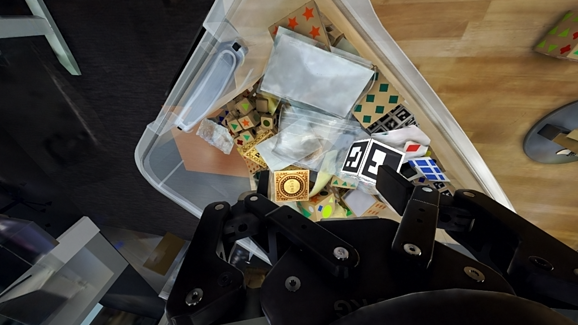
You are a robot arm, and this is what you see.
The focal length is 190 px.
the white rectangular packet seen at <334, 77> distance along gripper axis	8.8 centimetres
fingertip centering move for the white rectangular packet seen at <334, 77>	right 3.0 centimetres, up 7.8 centimetres
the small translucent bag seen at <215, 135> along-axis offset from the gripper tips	13.2 centimetres
